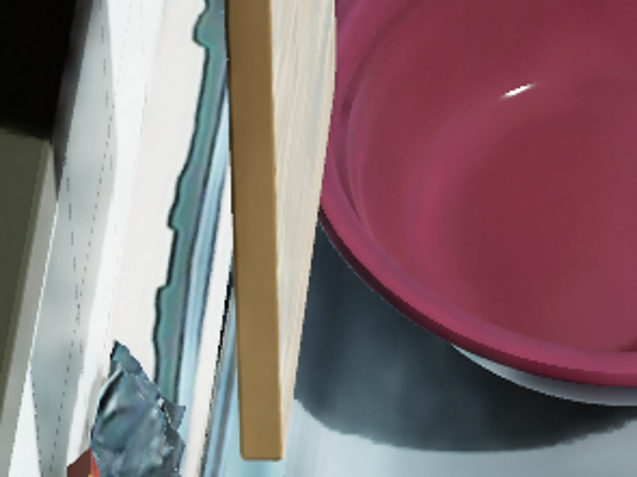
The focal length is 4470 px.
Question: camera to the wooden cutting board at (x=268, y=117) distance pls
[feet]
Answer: About 5.6 feet

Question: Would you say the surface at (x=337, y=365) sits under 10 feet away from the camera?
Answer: Yes

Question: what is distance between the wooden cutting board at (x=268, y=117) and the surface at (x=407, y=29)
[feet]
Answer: About 2.0 feet

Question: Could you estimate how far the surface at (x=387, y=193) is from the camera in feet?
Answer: About 7.5 feet

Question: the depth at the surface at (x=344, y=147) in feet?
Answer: About 7.4 feet

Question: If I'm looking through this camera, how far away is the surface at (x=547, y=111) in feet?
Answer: About 7.7 feet

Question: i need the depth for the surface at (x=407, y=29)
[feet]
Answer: About 7.6 feet

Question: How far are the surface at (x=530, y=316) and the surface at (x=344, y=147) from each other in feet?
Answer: About 0.4 feet

